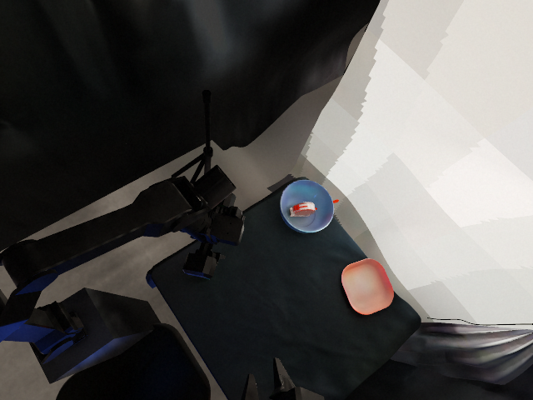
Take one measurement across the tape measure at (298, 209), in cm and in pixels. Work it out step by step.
Real span ≈ 7.8 cm
Endpoints: (288, 211), (316, 207)
Span in the image = √((316 − 288)² + (211 − 207)²) = 28 px
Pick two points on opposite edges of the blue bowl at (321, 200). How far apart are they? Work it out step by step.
Real span ≈ 14.7 cm
Endpoints: (279, 206), (333, 206)
Span in the image = 333 − 279 = 54 px
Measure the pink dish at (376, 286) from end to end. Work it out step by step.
Real span ≈ 12.5 cm
Endpoints: (346, 294), (387, 278)
Span in the image = √((387 − 346)² + (294 − 278)²) = 44 px
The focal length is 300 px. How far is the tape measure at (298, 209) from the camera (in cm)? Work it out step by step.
Depth = focal length × real span / span in the image = 300 × 7.8 / 28 = 83.6 cm
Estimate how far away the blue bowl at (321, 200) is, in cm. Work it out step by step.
Depth = focal length × real span / span in the image = 300 × 14.7 / 54 = 81.7 cm
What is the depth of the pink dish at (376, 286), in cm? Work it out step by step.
Depth = focal length × real span / span in the image = 300 × 12.5 / 44 = 85.2 cm
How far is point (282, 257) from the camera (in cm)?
80.3
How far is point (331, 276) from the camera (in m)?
0.806
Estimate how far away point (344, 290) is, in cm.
79.8
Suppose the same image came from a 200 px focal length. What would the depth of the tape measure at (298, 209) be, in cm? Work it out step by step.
Depth = focal length × real span / span in the image = 200 × 7.8 / 28 = 55.7 cm
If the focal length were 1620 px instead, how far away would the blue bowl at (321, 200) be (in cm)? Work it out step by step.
Depth = focal length × real span / span in the image = 1620 × 14.7 / 54 = 441.0 cm
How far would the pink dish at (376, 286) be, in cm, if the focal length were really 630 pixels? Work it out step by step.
Depth = focal length × real span / span in the image = 630 × 12.5 / 44 = 179.0 cm
